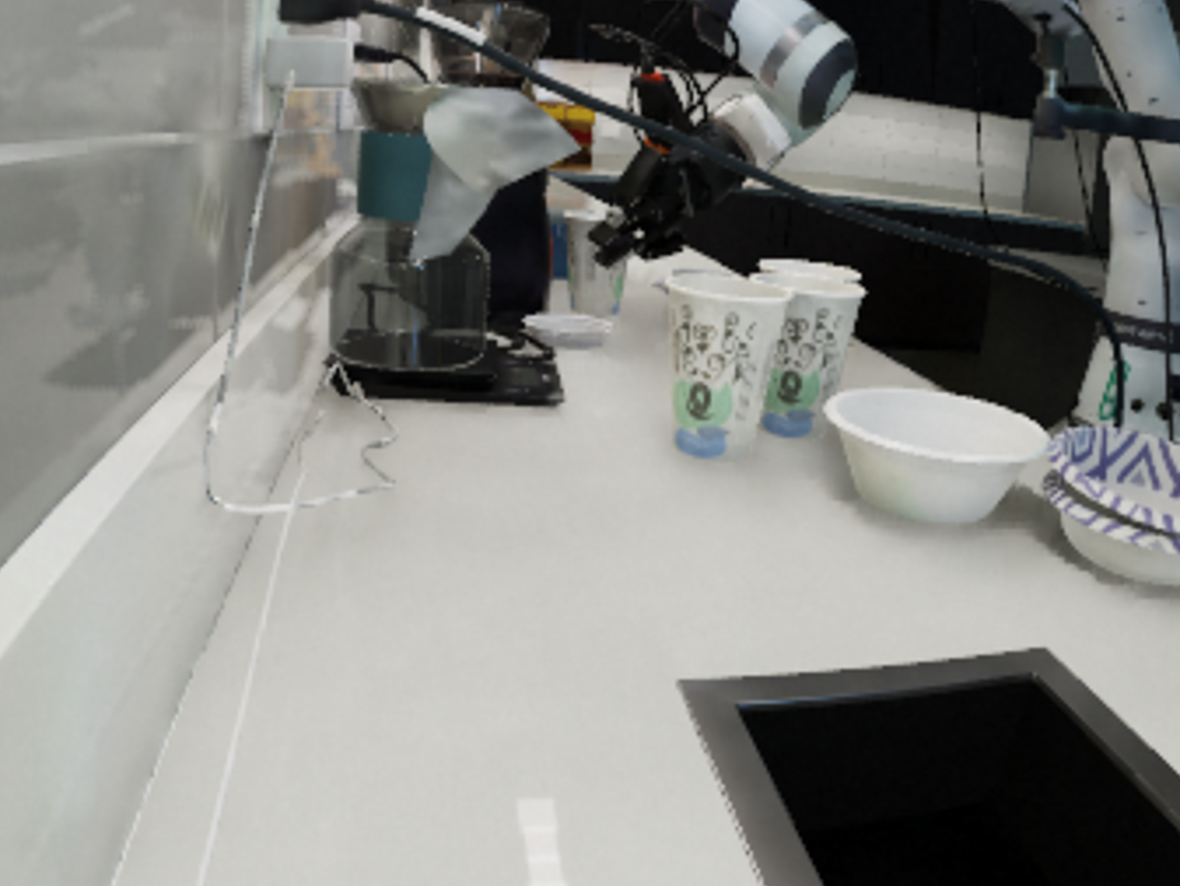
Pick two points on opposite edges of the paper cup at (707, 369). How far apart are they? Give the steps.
Real size ≈ 6.9 cm
Opposite edges: (668, 369), (770, 369)
Apparent size = 770 - 668 = 102 px
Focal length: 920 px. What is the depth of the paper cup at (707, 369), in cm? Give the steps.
Distance = focal length · real size / apparent size = 920 · 6.9 / 102 = 62.2 cm
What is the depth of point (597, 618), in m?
0.403
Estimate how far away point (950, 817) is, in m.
0.401
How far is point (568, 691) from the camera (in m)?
0.344
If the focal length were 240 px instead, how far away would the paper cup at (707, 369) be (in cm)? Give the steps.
Distance = focal length · real size / apparent size = 240 · 6.9 / 102 = 16.2 cm
